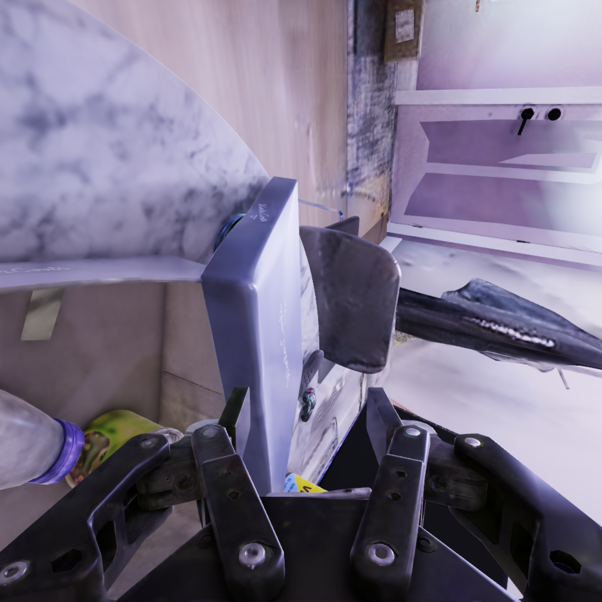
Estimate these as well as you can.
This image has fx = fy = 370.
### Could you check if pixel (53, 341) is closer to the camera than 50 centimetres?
Yes.

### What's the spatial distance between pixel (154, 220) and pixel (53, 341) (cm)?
12.8 centimetres.

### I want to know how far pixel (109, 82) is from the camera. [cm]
26.9 centimetres.

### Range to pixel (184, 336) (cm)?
35.5 centimetres.

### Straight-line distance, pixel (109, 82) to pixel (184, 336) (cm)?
21.3 centimetres.

